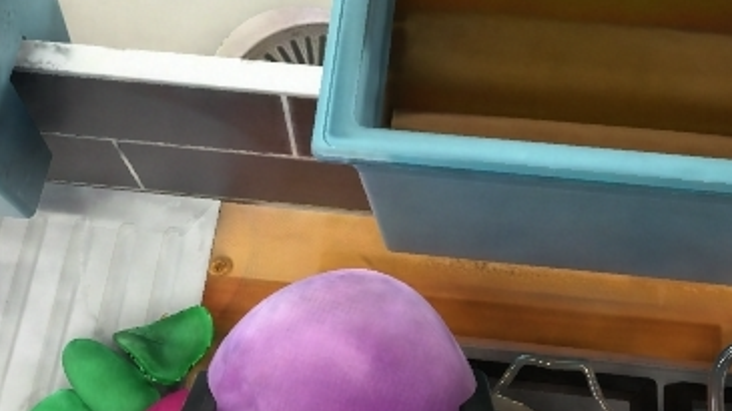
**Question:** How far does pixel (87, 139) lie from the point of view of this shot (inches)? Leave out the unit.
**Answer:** 12.6

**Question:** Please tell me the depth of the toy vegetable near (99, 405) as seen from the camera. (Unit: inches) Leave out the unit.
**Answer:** 12.4

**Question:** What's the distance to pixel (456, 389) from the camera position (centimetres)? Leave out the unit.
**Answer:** 17.7

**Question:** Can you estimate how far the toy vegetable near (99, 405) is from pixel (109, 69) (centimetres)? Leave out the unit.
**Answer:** 12.0

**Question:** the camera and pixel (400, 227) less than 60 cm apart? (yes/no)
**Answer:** yes

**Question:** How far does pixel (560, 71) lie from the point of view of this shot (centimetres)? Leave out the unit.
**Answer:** 22.5

